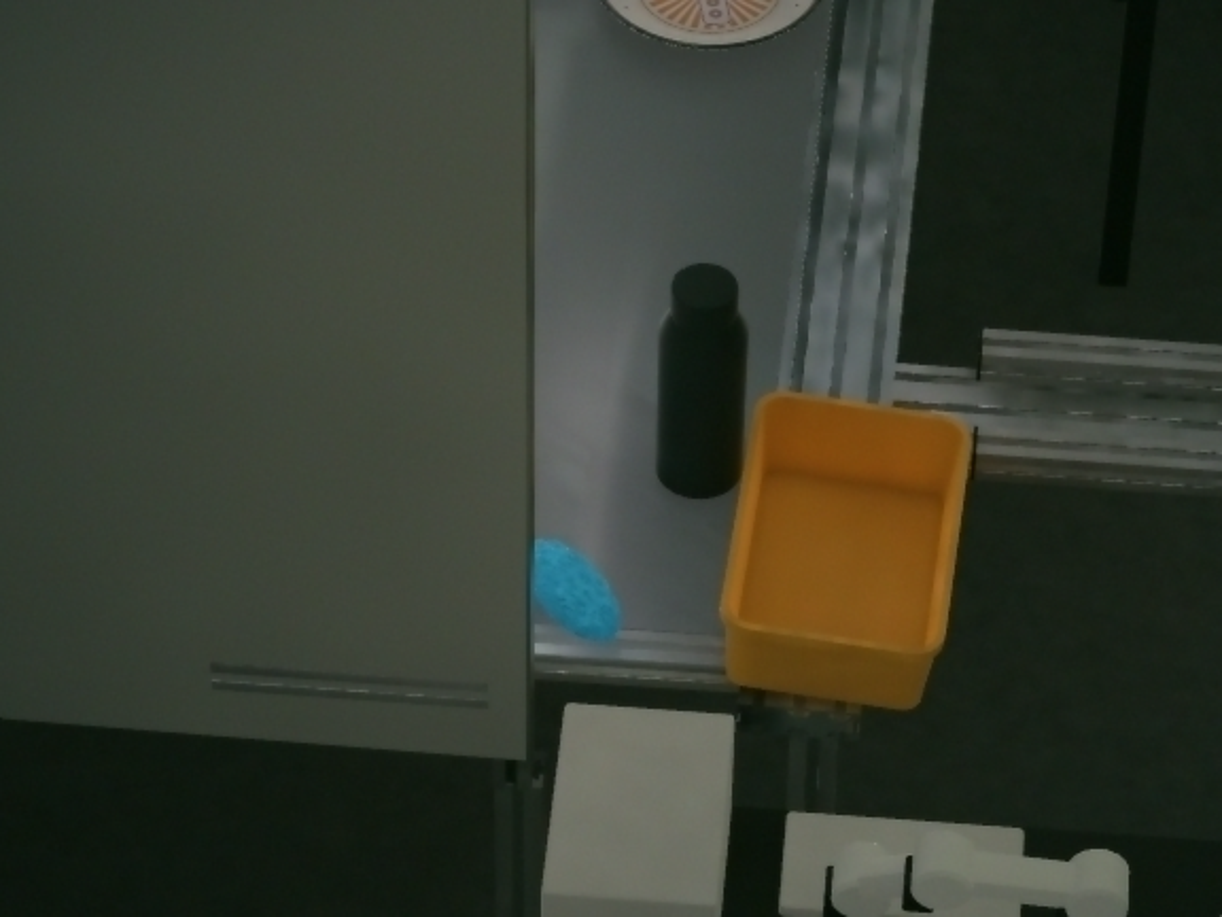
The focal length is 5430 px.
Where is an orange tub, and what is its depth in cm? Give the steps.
Location: (856, 610)
Opposite edges: (732, 533), (954, 567)
Size in the image = sqrt((954 - 732)^2 + (567 - 533)^2) = 225 px
True size ≈ 16.4 cm
Distance from the camera = focal length * true size / size in the image = 5430 * 16.4 / 225 = 395.8 cm
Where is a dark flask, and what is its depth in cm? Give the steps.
Location: (694, 351)
Opposite edges: (658, 380), (746, 382)
Size in the image = sqrt((746 - 658)^2 + (382 - 380)^2) = 88 px
True size ≈ 6.6 cm
Distance from the camera = focal length * true size / size in the image = 5430 * 6.6 / 88 = 407.2 cm
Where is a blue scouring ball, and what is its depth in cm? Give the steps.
Location: (556, 563)
Opposite edges: (547, 615), (597, 571)
Size in the image = sqrt((597 - 547)^2 + (615 - 571)^2) = 67 px
True size ≈ 4.9 cm
Distance from the camera = focal length * true size / size in the image = 5430 * 4.9 / 67 = 397.1 cm
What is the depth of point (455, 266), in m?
3.665
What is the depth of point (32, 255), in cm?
368.6
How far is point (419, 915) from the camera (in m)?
4.802
